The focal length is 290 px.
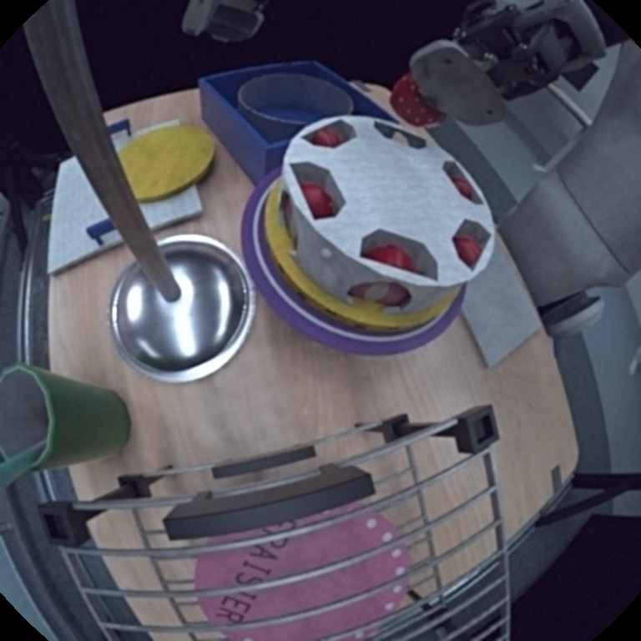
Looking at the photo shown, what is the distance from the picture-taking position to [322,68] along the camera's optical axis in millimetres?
328

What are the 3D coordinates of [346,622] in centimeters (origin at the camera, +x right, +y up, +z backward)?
(1.7, -20.1, -11.7)

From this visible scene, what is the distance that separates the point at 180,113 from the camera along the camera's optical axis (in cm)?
33.2

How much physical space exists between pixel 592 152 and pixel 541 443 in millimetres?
400

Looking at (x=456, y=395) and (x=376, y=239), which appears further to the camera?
(x=456, y=395)

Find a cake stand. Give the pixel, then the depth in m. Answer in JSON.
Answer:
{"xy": [290, 304], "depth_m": 0.177}

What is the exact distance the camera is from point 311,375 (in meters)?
0.251

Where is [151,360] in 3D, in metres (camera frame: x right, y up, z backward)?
(-0.145, -0.035, -0.217)

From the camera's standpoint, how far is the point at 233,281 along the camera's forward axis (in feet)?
0.831

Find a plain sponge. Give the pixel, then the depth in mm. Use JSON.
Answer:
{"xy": [153, 158], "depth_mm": 270}

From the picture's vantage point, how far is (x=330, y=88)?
32.5 cm

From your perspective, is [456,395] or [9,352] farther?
[9,352]

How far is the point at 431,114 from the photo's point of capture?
0.479 feet

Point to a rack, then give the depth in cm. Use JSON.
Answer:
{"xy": [302, 490], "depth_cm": 6.2}

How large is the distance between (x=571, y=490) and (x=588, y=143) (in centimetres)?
162.8

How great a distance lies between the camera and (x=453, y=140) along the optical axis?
1.553 metres

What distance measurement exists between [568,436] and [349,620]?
38.7 cm

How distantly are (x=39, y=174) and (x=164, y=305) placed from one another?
1649 mm

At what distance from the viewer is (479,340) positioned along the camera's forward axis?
0.291 metres

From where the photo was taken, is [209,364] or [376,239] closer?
[376,239]
